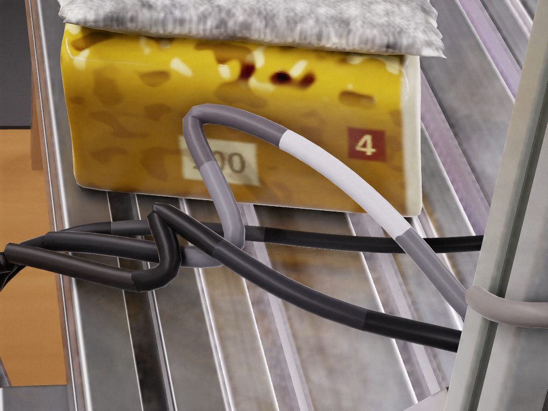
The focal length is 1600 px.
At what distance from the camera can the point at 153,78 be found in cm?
48.2

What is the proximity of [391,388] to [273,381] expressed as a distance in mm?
36

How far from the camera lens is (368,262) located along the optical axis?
1.693ft

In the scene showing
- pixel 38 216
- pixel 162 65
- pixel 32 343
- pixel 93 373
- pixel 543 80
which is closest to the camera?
pixel 543 80

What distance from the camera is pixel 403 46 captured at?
0.486m

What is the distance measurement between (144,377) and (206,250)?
0.143ft

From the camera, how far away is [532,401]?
1.179 feet

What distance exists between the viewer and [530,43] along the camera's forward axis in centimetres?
33.7

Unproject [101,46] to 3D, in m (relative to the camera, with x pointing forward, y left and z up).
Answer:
(0.482, 0.052, 0.048)

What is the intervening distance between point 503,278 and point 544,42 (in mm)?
63

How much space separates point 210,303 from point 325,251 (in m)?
0.047

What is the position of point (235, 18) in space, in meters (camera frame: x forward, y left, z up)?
(0.482, 0.012, 0.056)

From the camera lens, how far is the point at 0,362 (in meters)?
0.510

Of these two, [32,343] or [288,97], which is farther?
[32,343]

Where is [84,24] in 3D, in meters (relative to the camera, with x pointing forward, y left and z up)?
(0.472, 0.056, 0.053)

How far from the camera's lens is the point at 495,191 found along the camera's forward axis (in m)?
0.358

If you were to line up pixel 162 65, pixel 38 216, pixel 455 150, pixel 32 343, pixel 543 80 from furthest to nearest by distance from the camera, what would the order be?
pixel 38 216, pixel 32 343, pixel 455 150, pixel 162 65, pixel 543 80

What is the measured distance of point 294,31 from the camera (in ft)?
1.589

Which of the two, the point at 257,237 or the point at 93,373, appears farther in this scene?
the point at 257,237

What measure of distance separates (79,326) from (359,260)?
0.094 m

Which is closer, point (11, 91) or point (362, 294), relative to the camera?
point (362, 294)

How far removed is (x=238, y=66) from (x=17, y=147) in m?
1.438

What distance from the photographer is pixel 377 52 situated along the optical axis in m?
0.491
